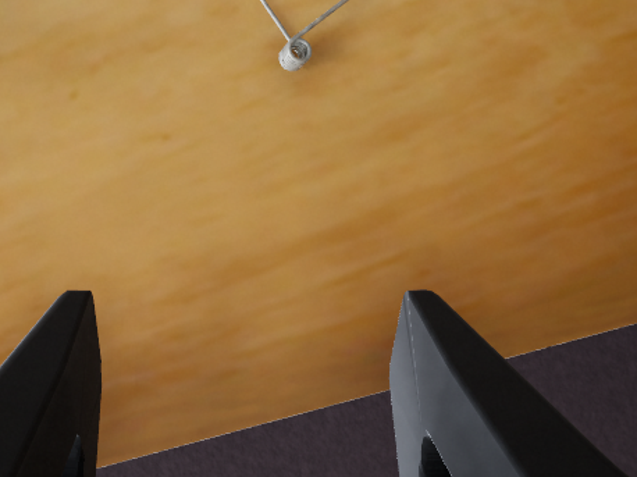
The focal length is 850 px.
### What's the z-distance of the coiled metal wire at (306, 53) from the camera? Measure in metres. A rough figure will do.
About 0.13 m

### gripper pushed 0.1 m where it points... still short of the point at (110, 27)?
No

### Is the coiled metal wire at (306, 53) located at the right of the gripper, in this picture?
Yes

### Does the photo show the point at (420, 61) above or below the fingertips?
Above

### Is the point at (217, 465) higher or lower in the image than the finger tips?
Lower

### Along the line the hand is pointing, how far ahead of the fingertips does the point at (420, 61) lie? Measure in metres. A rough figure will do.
About 0.05 m

